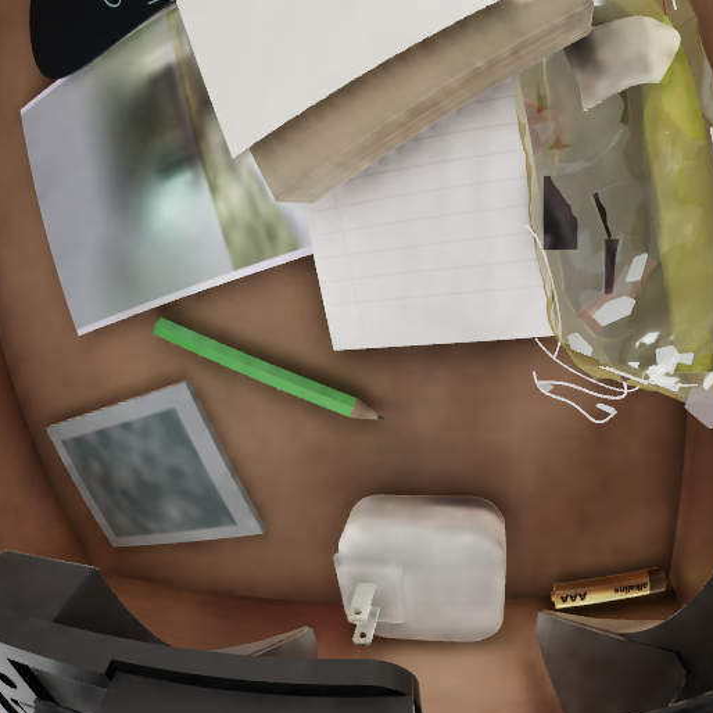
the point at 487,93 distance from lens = 11.3 cm.
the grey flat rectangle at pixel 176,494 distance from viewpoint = 20.2 cm.
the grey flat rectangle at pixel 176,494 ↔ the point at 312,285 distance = 11.3 cm.
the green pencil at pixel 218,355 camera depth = 17.0 cm.
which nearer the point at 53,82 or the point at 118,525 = The point at 53,82.
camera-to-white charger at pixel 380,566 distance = 16.1 cm.
